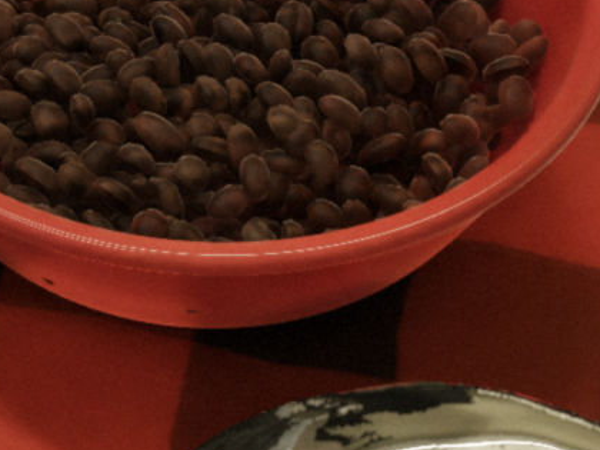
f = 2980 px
i need the depth for the point at (136, 83)
(A) 59cm
(B) 28cm
A

Quick one: depth of the point at (412, 176)?
(A) 16cm
(B) 32cm
(C) 60cm
C

Kindly provide the distance between the point at (467, 296) and the point at (136, 83).
(A) 12cm
(B) 5cm
(C) 8cm
C

Distance between the point at (412, 176) and the point at (182, 437) please
(A) 3cm
(B) 7cm
B

Give me the direct distance from the point at (257, 313) to the point at (449, 279).
(A) 3cm
(B) 22cm
(C) 5cm
(D) 11cm
C

Camera-to-point at (257, 313) range?
(A) 150cm
(B) 92cm
(C) 57cm
C

Need depth of the point at (92, 252) from the camera.
(A) 110cm
(B) 53cm
B

